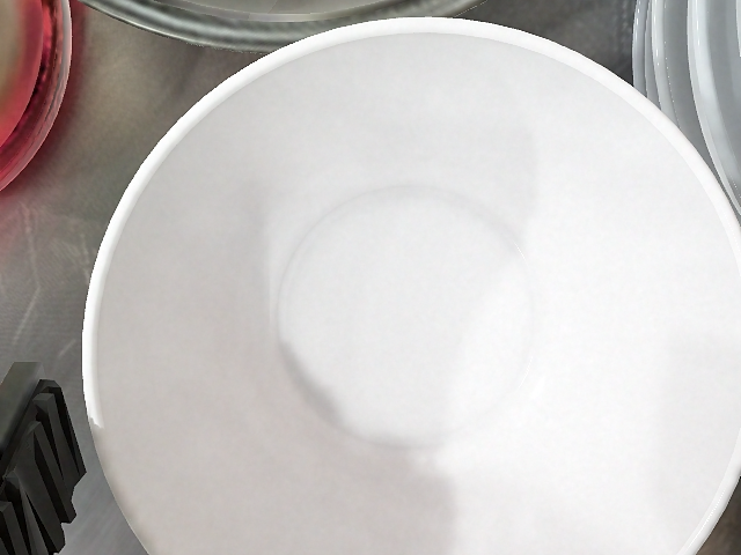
Relative to the jaws, the side-to-side position of pixel (470, 481) is 1.2cm right.
Lining my fingers up with pixel (433, 304) takes a sideways move of 0.6cm right.
The estimated depth of pixel (433, 304) from the camera is 16.0cm.
Looking through the camera, pixel (506, 147) is about 14.5cm away.
